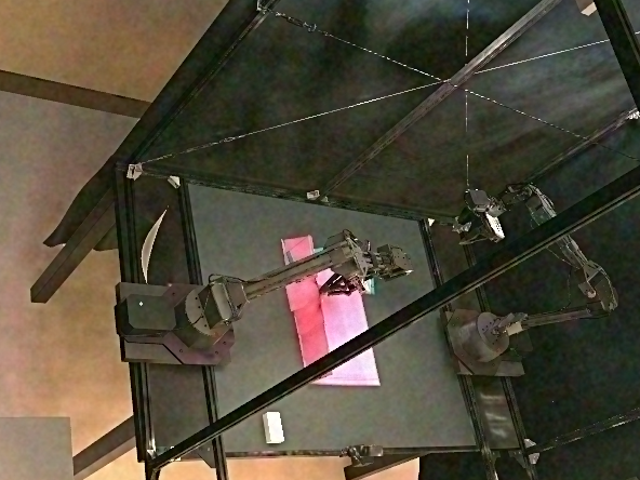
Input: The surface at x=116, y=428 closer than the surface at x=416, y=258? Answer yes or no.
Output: yes
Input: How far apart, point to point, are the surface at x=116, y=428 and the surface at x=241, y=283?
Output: 0.48 m
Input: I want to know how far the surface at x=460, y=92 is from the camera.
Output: 2.09 m
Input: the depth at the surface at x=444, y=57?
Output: 1.94 m
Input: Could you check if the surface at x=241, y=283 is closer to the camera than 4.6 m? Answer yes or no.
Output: yes
